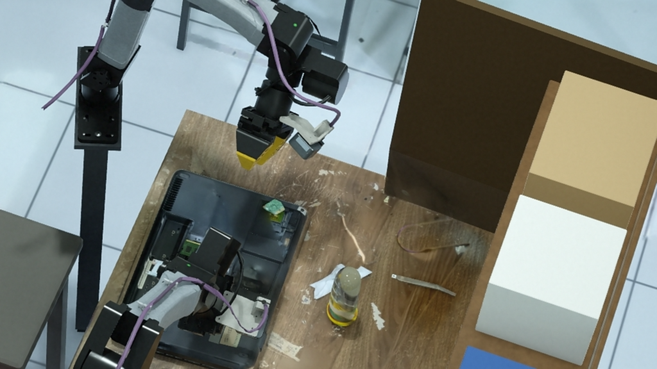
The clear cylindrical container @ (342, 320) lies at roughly 433 centimeters from the camera.
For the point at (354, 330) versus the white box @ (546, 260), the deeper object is the point at (354, 330).
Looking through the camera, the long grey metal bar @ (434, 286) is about 440 centimeters away.
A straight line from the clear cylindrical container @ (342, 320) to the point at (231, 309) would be 38 centimeters long.
